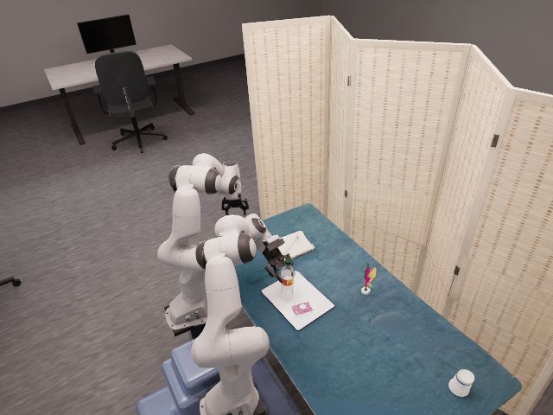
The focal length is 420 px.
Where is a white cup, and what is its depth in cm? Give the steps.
Pixel: (463, 385)
Endpoints: (456, 394), (466, 369)
Size in pixels = √((466 − 456)² + (394 − 369)²) = 27 px
Physical size ≈ 10.5 cm
Depth = focal length × physical size / size in pixels = 420 × 10.5 / 27 = 163.3 cm
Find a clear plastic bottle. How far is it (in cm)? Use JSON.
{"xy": [289, 276], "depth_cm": 186.8}
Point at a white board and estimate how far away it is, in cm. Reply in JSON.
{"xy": [298, 321], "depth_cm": 188.0}
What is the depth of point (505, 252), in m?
1.732
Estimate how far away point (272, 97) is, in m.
2.584
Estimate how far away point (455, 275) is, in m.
1.965
